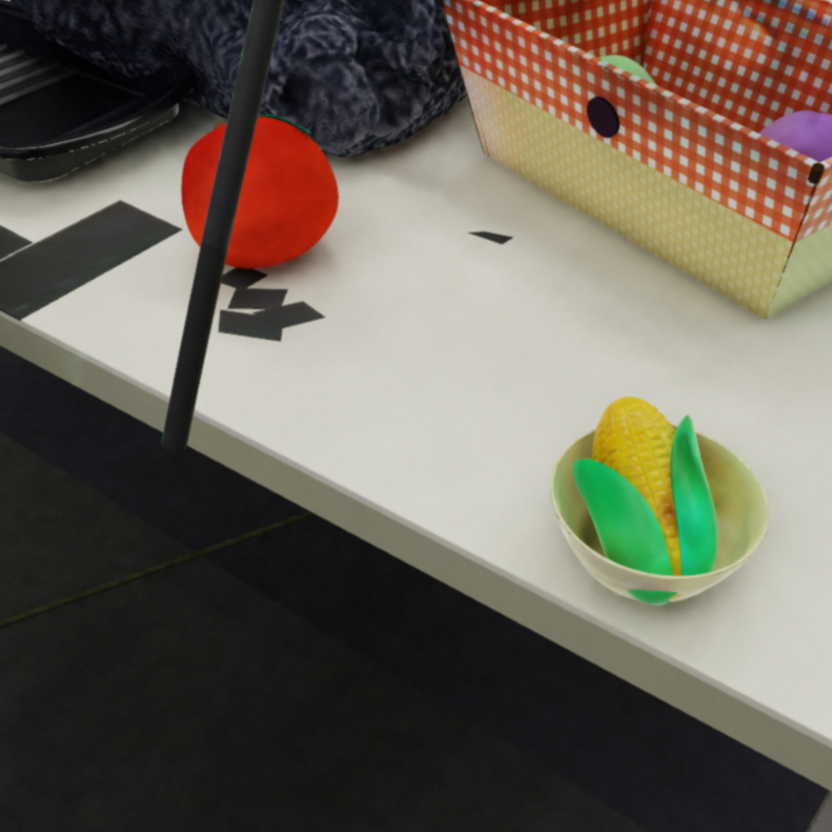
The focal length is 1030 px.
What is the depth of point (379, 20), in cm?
62.6
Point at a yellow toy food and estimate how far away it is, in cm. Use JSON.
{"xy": [646, 522], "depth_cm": 36.4}
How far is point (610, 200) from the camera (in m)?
0.573
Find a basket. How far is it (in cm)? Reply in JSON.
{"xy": [632, 137], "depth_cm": 52.6}
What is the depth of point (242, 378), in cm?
47.7
